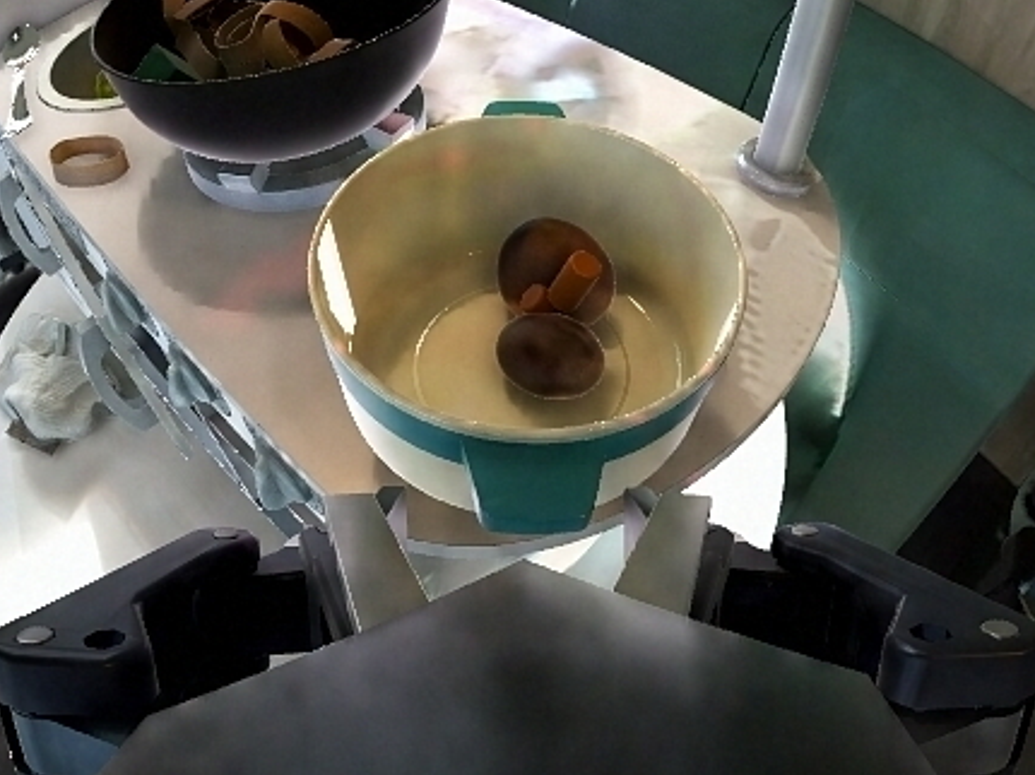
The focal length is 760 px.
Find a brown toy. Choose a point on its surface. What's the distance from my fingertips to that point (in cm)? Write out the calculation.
Where the fingertips would meet: pixel (515, 524), depth ≈ 18.1 cm
Brown toy: pixel (554, 280), depth ≈ 24.9 cm
Ahead = object depth − fingertip depth = 24.9 − 18.1 = 6.8 cm
Right of the fingertips ≈ 1.3 cm
Down from the fingertips ≈ -6.6 cm
Total distance = √(ahead² + right² + down²) = √(6.8² + 1.3² + (-6.6)²) = 9.6 cm
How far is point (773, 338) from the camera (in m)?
0.303
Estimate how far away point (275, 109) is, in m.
0.272
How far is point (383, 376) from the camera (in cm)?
25.4
